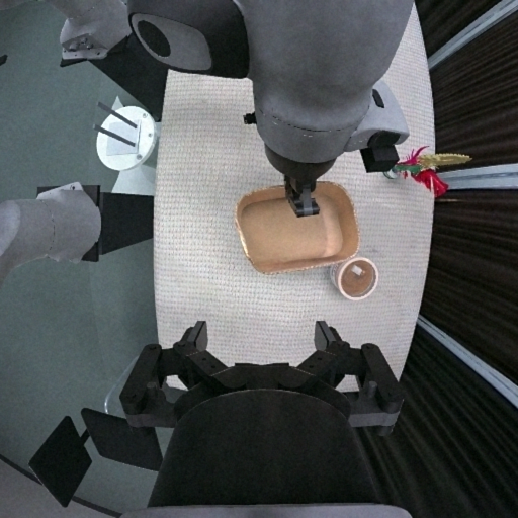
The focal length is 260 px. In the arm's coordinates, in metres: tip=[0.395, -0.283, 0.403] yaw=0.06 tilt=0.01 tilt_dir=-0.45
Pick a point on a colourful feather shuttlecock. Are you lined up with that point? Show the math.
Colourful feather shuttlecock: pixel (423, 176)
Spot straight below the gripper: (258, 256)
Offset right in the image ~ 0.276 m
Offset up in the image ~ 0.159 m
Image right, in the arm's axes = (cos(yaw), sin(yaw)) = (cos(0.06), sin(0.06)) = (0.998, 0.060)
Image up, in the arm's axes = (-sin(yaw), cos(yaw)) = (-0.060, 0.998)
Move = offset right * image right + offset up * image up = 0.276 * (0.998, 0.060) + 0.159 * (-0.060, 0.998) = (0.266, 0.175) m
New position = tip + move = (0.395, -0.283) + (0.266, 0.175) = (0.661, -0.108) m
Distance to move = sqrt(0.266**2 + 0.175**2) = 0.318 m
Lined up (within 0.02 m)? 0.318 >= 0.02, so no
